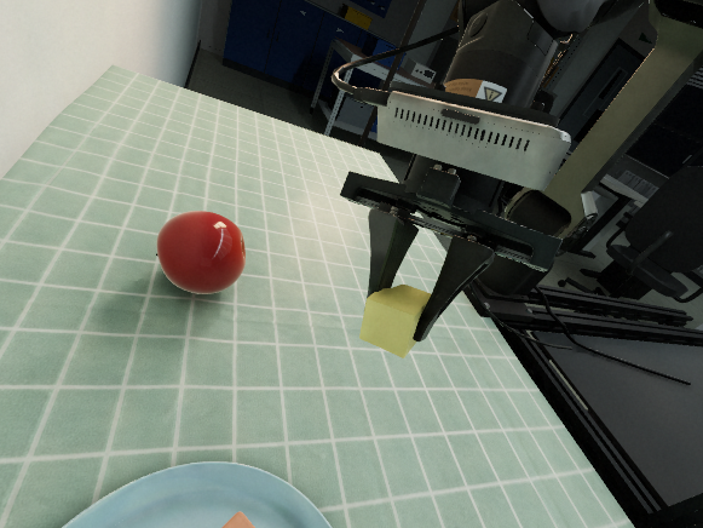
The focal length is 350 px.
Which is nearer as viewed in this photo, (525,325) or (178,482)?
(178,482)

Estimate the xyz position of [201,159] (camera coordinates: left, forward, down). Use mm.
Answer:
(234, 546, -163)

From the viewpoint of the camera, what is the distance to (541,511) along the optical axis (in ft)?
1.00

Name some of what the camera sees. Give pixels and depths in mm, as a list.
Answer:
- yellow block (385,325): 225 mm
- red apple (213,248): 301 mm

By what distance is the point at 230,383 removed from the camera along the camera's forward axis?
284mm

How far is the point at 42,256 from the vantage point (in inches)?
12.01

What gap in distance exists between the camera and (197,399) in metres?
0.26

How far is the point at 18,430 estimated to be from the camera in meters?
0.21

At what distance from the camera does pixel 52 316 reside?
10.57 inches

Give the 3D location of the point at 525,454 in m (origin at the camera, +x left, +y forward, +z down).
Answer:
(-0.176, 0.349, 0.193)

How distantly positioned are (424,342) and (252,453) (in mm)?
239

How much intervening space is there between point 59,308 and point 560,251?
0.57 meters

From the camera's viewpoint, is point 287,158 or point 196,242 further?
point 287,158

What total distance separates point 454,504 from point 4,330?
367 millimetres

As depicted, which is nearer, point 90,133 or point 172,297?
point 172,297

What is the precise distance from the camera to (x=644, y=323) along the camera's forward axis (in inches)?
30.10

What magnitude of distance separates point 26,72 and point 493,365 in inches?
24.67

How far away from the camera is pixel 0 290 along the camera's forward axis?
0.878 feet
